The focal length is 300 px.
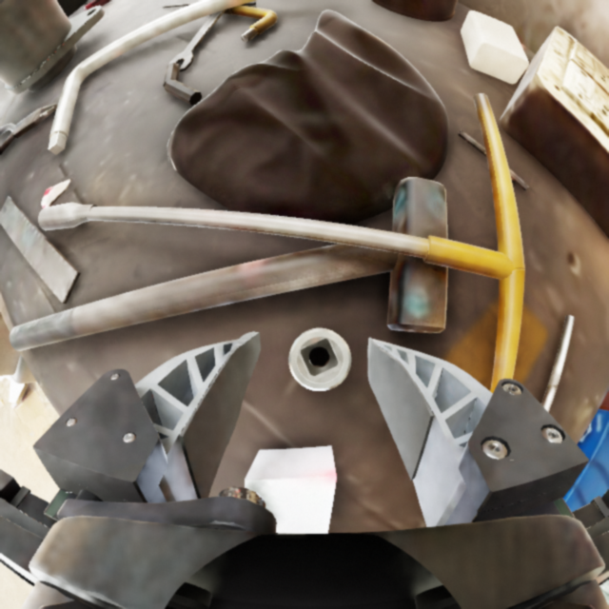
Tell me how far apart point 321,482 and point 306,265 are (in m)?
0.094

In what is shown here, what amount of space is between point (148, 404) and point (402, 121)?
182 mm

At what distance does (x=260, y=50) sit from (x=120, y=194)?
15.1 cm

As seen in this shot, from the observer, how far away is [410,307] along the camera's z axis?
12.6cm

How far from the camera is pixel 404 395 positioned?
80 millimetres

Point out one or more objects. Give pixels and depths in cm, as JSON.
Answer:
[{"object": "flat grey metal strip", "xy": [57, 269], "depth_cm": 15.6}, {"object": "dark brown rag", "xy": [318, 163], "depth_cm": 13.4}, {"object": "silver socket", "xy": [304, 378], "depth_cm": 11.1}]

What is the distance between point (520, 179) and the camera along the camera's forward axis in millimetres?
153

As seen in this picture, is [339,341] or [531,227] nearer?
[339,341]

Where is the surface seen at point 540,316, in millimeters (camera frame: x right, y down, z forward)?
(146, 7, 148)

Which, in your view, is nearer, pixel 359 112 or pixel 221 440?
pixel 221 440

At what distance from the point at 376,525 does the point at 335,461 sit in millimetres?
52

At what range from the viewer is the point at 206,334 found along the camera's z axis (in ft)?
0.503

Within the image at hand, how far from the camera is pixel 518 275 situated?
0.110 m

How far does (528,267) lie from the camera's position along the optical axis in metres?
0.152

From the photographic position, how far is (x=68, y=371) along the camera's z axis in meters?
0.154

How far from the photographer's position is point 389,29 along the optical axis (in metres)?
0.176

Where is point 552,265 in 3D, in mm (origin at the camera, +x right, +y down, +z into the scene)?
(162, -25, 151)
